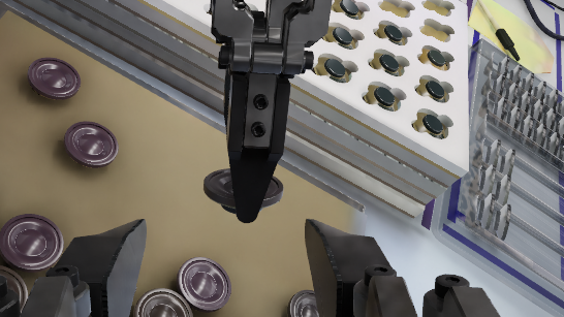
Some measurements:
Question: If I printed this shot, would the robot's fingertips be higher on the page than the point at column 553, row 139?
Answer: No.

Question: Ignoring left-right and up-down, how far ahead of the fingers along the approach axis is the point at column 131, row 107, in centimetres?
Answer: 24.6 centimetres.

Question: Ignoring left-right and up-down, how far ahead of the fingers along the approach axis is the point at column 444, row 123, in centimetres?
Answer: 34.9 centimetres.

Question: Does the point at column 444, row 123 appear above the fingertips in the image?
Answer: Yes.

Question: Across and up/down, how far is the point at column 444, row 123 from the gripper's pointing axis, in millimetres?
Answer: Right by 180 millimetres / down by 33 millimetres.

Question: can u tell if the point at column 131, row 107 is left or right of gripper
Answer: Left.

